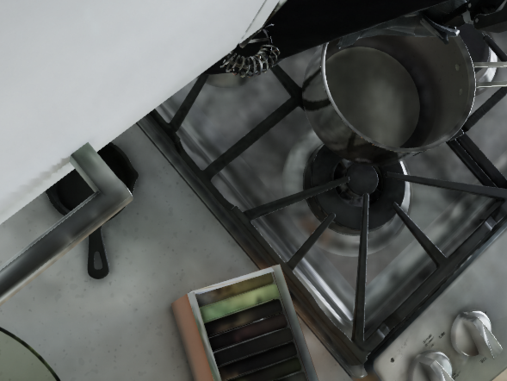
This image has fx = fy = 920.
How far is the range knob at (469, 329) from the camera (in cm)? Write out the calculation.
Physical size ≈ 5.4 cm
Edges: (461, 312), (481, 355)
Apparent size = √((481 − 461)² + (355 − 312)²) = 47 px
Depth = focal length × physical size ÷ apparent size = 920 × 5.4 ÷ 47 = 105.7 cm
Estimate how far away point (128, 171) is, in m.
0.989
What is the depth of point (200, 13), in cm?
38.7
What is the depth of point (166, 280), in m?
0.984
